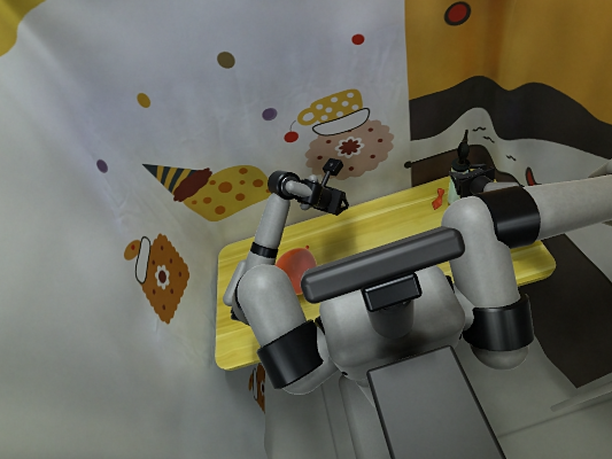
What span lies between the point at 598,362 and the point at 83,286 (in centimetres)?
136.3

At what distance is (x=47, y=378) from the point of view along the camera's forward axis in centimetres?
52.9

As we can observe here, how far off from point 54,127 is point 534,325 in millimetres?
1555

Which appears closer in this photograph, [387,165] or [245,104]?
[245,104]

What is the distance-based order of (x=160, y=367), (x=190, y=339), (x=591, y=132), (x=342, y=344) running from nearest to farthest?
(x=342, y=344) → (x=591, y=132) → (x=160, y=367) → (x=190, y=339)

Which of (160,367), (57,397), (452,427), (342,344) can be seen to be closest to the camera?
(452,427)

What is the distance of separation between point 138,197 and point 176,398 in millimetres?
512

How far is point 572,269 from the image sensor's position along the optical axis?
85.5 cm

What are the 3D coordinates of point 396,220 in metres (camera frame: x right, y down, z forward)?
(0.314, -0.030, 1.067)

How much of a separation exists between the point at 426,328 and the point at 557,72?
0.657 m

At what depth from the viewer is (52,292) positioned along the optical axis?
1.842 ft

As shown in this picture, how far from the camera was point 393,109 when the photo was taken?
2.783 ft

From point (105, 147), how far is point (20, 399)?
502 mm

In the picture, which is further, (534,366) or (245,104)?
(534,366)

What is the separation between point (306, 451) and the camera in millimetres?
1388

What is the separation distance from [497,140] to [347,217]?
0.533 m

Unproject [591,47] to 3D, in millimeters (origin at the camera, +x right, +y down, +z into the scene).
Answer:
(544, -346, 562)

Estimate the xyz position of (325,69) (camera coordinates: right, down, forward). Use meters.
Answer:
(0.048, -0.369, 0.731)

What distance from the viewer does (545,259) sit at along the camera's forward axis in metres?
0.850

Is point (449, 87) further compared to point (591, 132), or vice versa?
point (449, 87)

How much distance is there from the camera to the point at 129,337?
72.0 centimetres

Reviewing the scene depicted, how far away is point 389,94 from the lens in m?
0.812

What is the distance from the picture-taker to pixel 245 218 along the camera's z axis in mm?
1111
